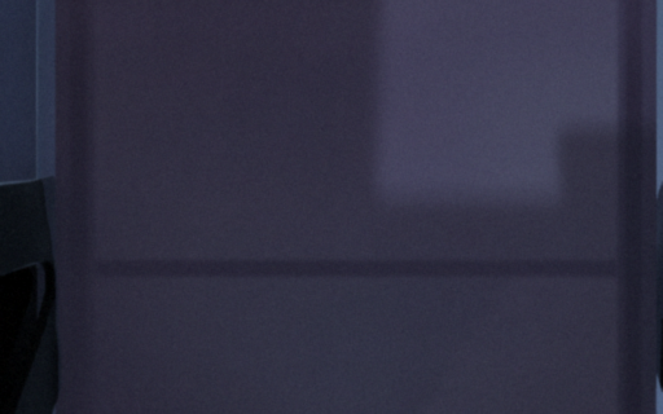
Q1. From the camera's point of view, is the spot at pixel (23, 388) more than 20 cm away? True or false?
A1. False

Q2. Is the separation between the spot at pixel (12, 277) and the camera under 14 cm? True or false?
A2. True

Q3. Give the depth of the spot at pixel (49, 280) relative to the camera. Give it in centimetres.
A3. It's roughly 8.6 cm from the lens.

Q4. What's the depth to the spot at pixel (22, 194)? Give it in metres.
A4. The spot at pixel (22, 194) sits about 0.080 m away.

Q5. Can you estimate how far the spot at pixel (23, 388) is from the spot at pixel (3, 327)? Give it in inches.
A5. roughly 0.3 in

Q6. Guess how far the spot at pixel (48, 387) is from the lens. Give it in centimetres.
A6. Roughly 8.4 cm.

